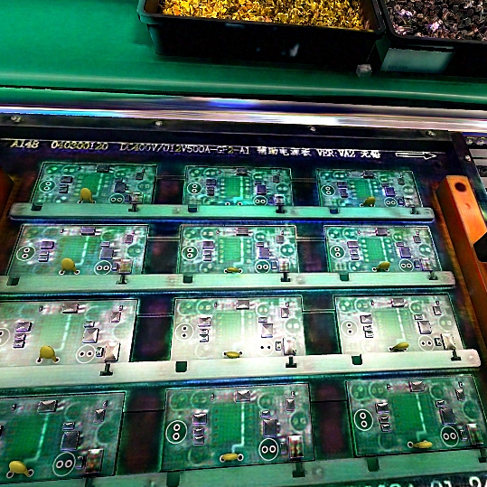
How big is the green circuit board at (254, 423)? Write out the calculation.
Real span ~ 6.6 cm
Endpoints: (163, 430), (310, 420)
Span in pixels = sqrt((310 - 163)**2 + (430 - 420)**2) = 147 px
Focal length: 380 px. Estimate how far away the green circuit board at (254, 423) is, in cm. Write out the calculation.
Depth = focal length * real span / span in pixels = 380 * 6.6 / 147 = 17.1 cm
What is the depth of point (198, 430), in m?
0.168
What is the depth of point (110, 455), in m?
0.161
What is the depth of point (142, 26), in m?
0.308
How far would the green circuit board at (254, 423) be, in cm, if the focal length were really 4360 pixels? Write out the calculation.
Depth = focal length * real span / span in pixels = 4360 * 6.6 / 147 = 195.8 cm
